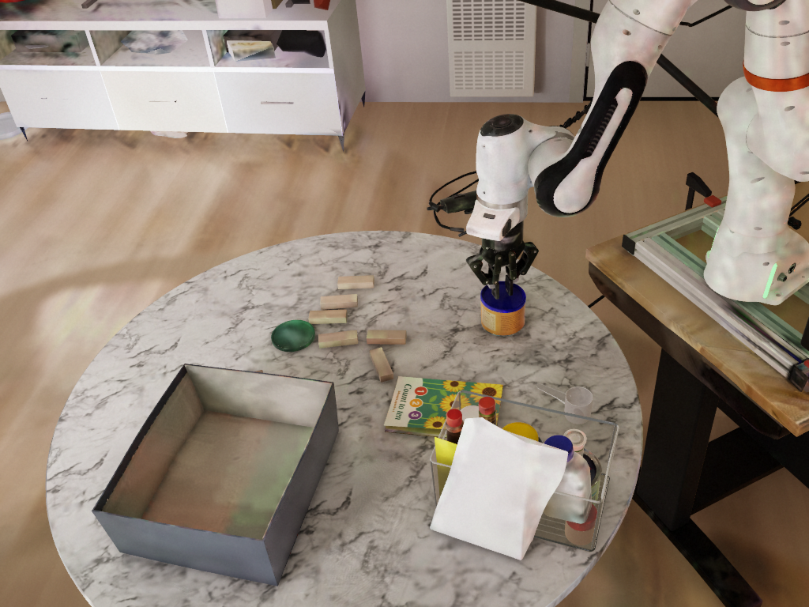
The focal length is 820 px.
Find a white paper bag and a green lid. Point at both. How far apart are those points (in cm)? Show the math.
White paper bag: pixel (487, 508), depth ≈ 116.9 cm
Green lid: pixel (296, 334), depth ≈ 160.7 cm
Gap across the image ≈ 40.3 cm
Depth gap = 160.7 - 116.9 = 43.8 cm
Straight-line distance = sqrt(gap across the image^2 + depth gap^2) = sqrt(40.3^2 + 43.8^2) = 59.5 cm
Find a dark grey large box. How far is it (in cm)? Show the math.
Position in the image: (267, 450)
Opposite edges: (177, 565), (255, 371)
Span in the image = sqrt((255 - 177)^2 + (565 - 371)^2) = 209 px
Actual span ≈ 33.0 cm
Depth = focal length * actual span / span in the image = 820 * 33.0 / 209 = 129.5 cm
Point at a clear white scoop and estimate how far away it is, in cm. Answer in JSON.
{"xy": [576, 405], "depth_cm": 141.8}
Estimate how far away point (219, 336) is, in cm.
162.8
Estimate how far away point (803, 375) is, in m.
1.428
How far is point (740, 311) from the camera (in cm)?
156.2
